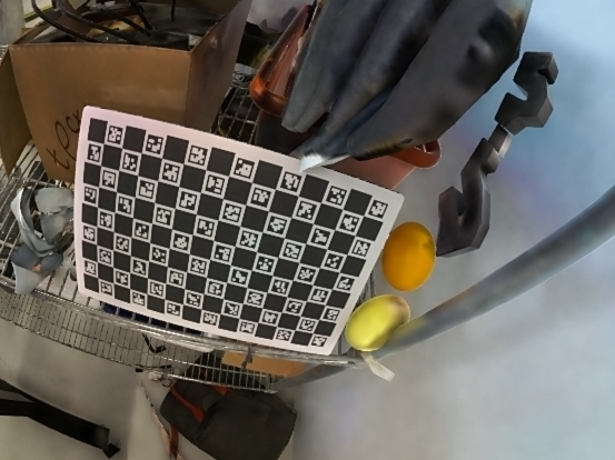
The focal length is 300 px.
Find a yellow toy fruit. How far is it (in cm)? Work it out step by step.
Position in the image: (382, 321)
Opposite edges: (350, 345), (400, 297)
Apparent size = sqrt((400 - 350)^2 + (345 - 297)^2) = 69 px
True size: about 7.4 cm
Depth = focal length * true size / apparent size = 300 * 7.4 / 69 = 32.2 cm
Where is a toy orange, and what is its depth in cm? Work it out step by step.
Position in the image: (415, 263)
Opposite edges: (408, 222), (408, 291)
Apparent size = 291 - 222 = 69 px
True size: about 7.4 cm
Depth = focal length * true size / apparent size = 300 * 7.4 / 69 = 32.2 cm
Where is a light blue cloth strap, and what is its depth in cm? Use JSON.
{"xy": [20, 205], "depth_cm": 25.2}
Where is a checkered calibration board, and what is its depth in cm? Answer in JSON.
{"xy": [207, 209], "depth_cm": 24.1}
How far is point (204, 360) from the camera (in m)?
0.838
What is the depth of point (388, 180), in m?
0.293
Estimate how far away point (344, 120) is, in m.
0.187
